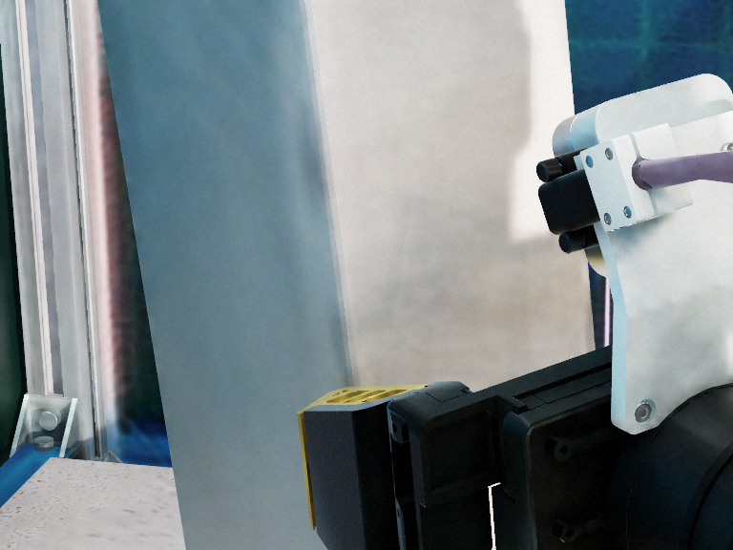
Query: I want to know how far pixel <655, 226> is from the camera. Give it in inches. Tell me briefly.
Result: From where the picture was taken, pixel <655, 226> is about 22 inches away.
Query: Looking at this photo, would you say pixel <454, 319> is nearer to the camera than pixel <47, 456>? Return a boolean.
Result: true
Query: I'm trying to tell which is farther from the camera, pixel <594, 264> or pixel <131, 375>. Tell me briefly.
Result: Checking pixel <594, 264> against pixel <131, 375>, the farther from the camera turns out to be pixel <131, 375>.
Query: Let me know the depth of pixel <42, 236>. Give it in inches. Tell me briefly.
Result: In camera coordinates, pixel <42, 236> has a depth of 45 inches.
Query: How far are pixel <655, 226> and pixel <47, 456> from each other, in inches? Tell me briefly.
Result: The actual distance between pixel <655, 226> and pixel <47, 456> is close to 25 inches.
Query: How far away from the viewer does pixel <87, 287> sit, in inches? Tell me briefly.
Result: The depth of pixel <87, 287> is 46 inches.
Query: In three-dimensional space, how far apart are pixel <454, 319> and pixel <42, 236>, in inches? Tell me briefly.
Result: distance from pixel <454, 319> to pixel <42, 236> is roughly 21 inches
